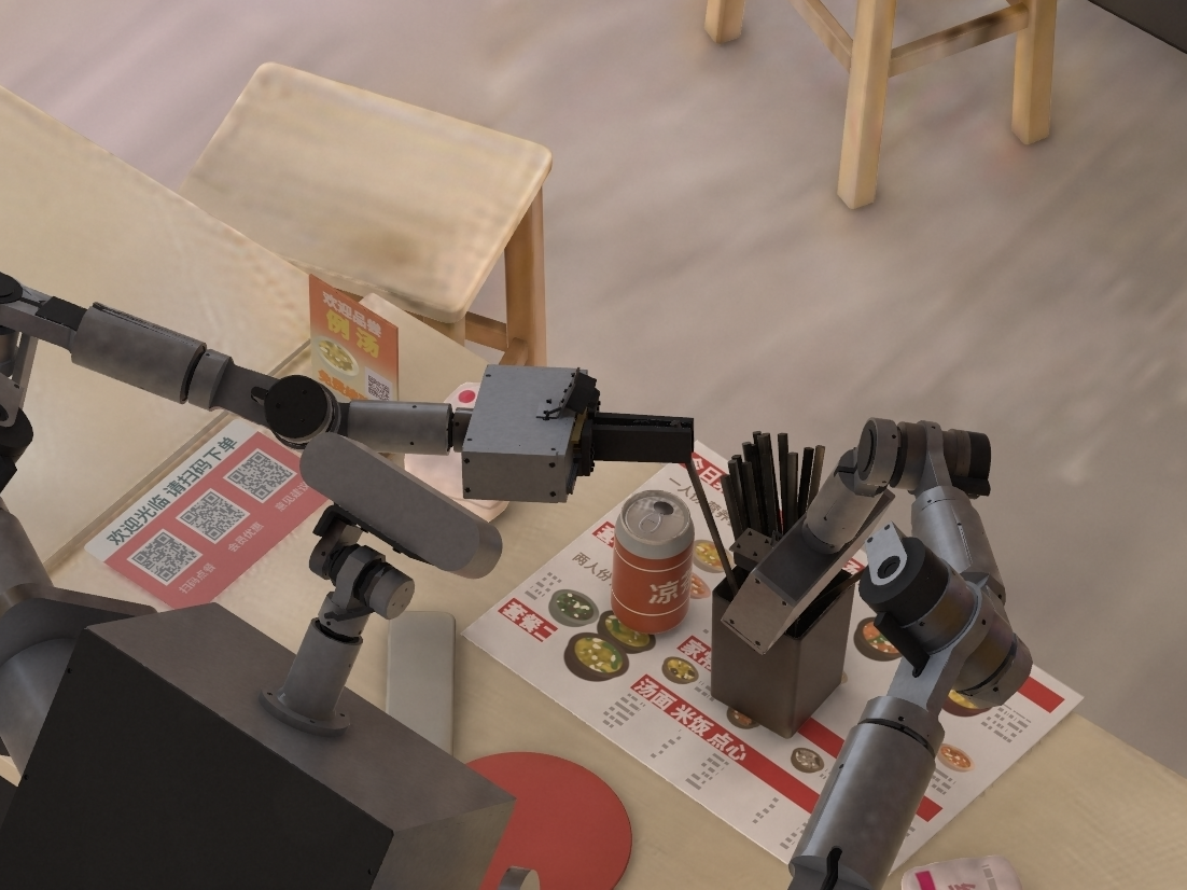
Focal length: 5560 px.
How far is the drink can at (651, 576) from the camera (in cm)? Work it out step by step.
True size ≈ 12.3 cm
Edges: (648, 633), (657, 490)
Apparent size = √((657 − 648)² + (633 − 490)²) = 143 px
Distance from the camera = focal length × true size ÷ apparent size = 5560 × 12.3 ÷ 143 = 478.2 cm
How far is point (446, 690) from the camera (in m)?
4.547
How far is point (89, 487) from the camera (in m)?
4.716
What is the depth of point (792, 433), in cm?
579.6
